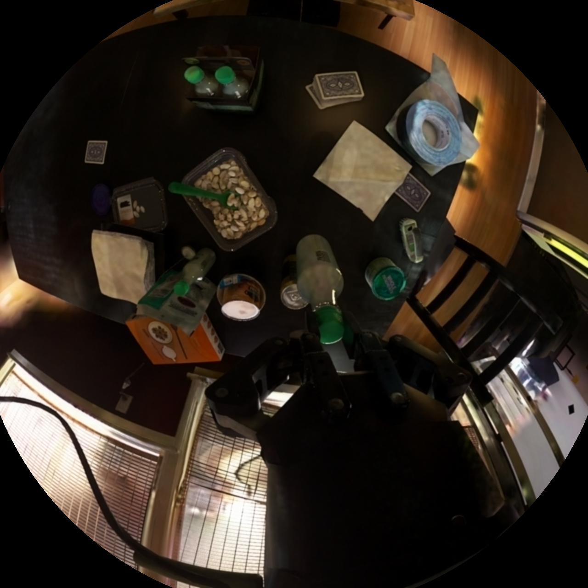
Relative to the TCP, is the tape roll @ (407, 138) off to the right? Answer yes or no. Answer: Yes
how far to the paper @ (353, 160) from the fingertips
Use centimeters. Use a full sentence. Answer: The paper @ (353, 160) lies roughly 38.4 cm from the fingertips.
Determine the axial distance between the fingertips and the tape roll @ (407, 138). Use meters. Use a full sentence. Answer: Depth-wise, along the approach, the tape roll @ (407, 138) lies in front of the fingers by 0.252 m.
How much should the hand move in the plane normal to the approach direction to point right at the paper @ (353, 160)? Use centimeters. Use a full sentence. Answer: In the gripper's own frame, pointing the fingers straight at the paper @ (353, 160) calls for a shift of 10.1 cm to the right and 21.3 cm up.
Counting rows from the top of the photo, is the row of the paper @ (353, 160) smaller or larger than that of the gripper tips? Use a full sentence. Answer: The row number is smaller for the paper @ (353, 160).
